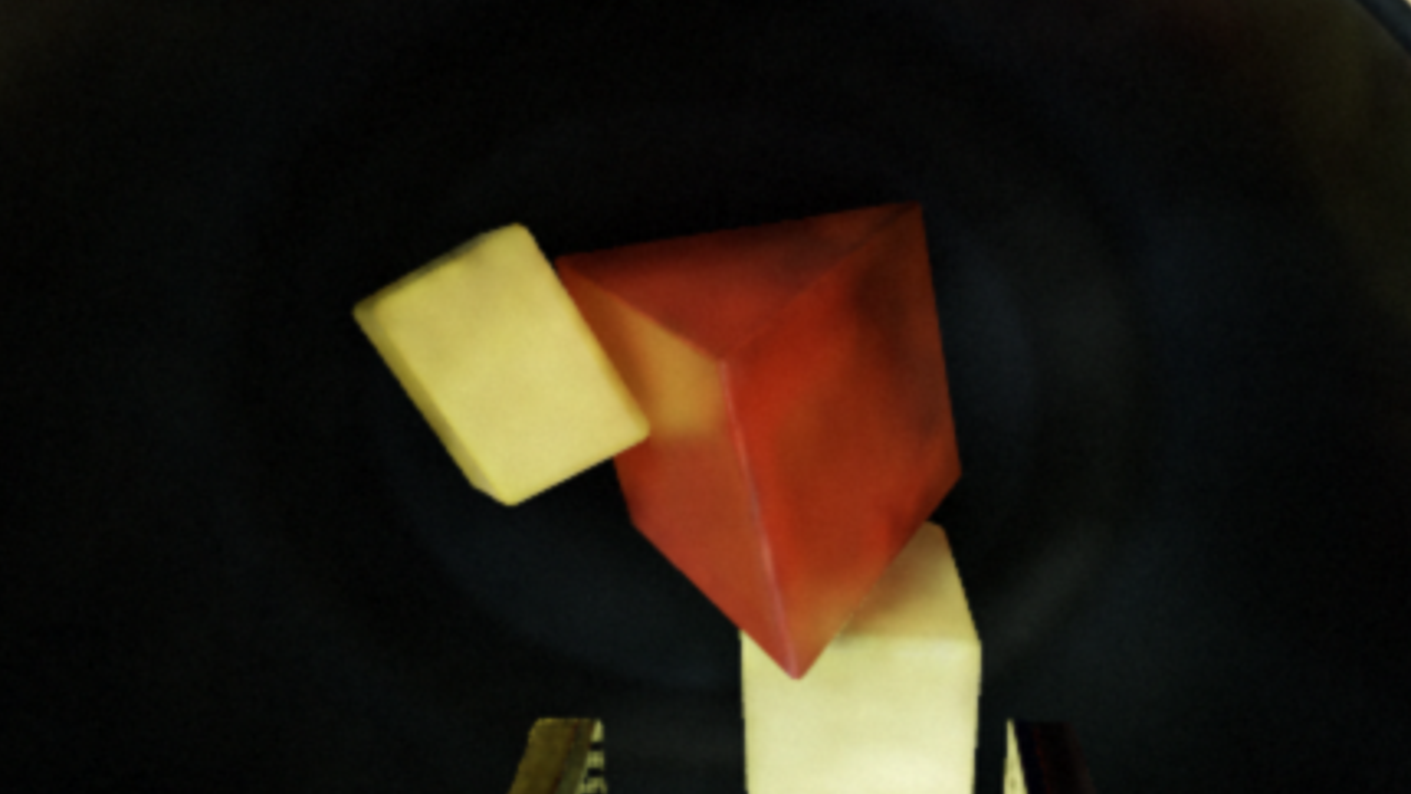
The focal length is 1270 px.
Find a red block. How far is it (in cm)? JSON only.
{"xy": [776, 339], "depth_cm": 12.8}
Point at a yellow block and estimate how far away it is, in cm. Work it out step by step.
Pixel: (556, 405)
Edge pixels: (433, 261), (569, 475)
Size in pixels = √((569 − 433)² + (475 − 261)²) = 254 px
Actual size ≈ 2.8 cm
Distance from the camera = focal length × actual size / size in pixels = 1270 × 2.8 / 254 = 14.0 cm
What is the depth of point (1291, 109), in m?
0.12
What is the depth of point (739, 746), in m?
0.19
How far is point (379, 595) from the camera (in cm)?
17.8
